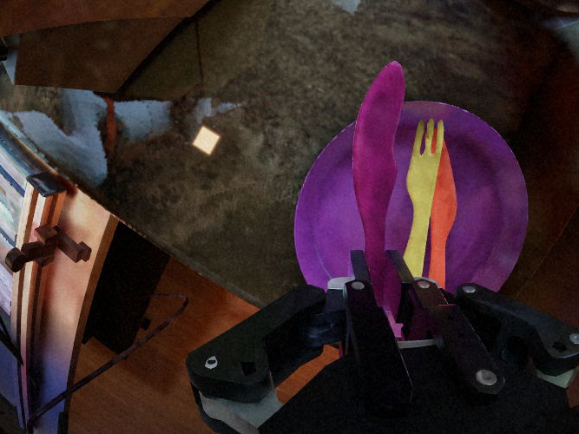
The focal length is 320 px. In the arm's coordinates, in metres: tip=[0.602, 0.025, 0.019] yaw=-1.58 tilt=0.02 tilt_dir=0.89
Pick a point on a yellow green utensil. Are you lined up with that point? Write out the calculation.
Yellow green utensil: at (422, 195)
Where the gripper would land: (355, 224)
Gap right in the picture ≈ 0.048 m
Gap up in the picture ≈ 0.026 m
Picture right, in the arm's axes = (cos(yaw), sin(yaw)) = (cos(-1.58), sin(-1.58)) = (-0.009, -1.000)
Picture up, in the arm's axes = (-sin(yaw), cos(yaw)) = (1.000, -0.009)
Move = gap right * picture right + gap up * picture up = 0.048 * (-0.009, -1.000) + 0.026 * (1.000, -0.009) = (0.026, -0.048) m
Goal = tip + move = (0.602, 0.025) + (0.026, -0.048) = (0.628, -0.023) m
Distance to move = sqrt(0.026^2 + (-0.048)^2) = 0.055 m
Lined up (within 0.02 m)? 0.055 >= 0.02, so no
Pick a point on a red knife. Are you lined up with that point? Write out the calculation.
Red knife: at (439, 209)
Where the gripper would land: (355, 224)
Gap right in the picture ≈ 0.062 m
Gap up in the picture ≈ 0.017 m
Picture right, in the arm's axes = (cos(yaw), sin(yaw)) = (cos(-1.58), sin(-1.58)) = (-0.009, -1.000)
Picture up, in the arm's axes = (-sin(yaw), cos(yaw)) = (1.000, -0.009)
Move = gap right * picture right + gap up * picture up = 0.062 * (-0.009, -1.000) + 0.017 * (1.000, -0.009) = (0.016, -0.062) m
Goal = tip + move = (0.602, 0.025) + (0.016, -0.062) = (0.618, -0.037) m
Distance to move = sqrt(0.016^2 + (-0.062)^2) = 0.064 m
Lined up (within 0.02 m)? 0.064 >= 0.02, so no
